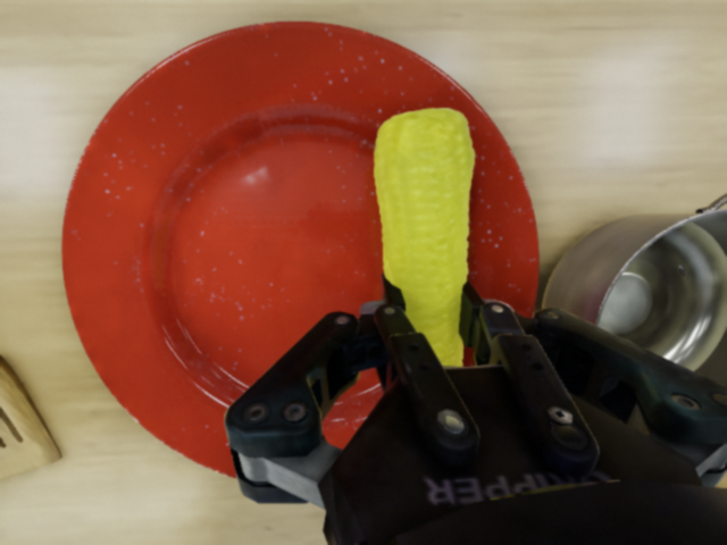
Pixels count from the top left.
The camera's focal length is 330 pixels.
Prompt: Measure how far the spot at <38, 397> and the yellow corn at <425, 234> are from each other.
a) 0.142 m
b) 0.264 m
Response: b)

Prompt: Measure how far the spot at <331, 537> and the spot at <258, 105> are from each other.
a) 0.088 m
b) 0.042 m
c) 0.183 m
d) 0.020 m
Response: c)

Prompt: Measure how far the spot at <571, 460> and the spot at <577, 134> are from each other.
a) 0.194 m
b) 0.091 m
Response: a)

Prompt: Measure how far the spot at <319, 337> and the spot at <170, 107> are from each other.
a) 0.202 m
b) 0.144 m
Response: b)

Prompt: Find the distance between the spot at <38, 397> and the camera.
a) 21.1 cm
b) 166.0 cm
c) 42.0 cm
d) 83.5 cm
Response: a)

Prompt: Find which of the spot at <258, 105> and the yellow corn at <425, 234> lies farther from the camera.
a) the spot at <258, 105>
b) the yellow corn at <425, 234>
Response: a)

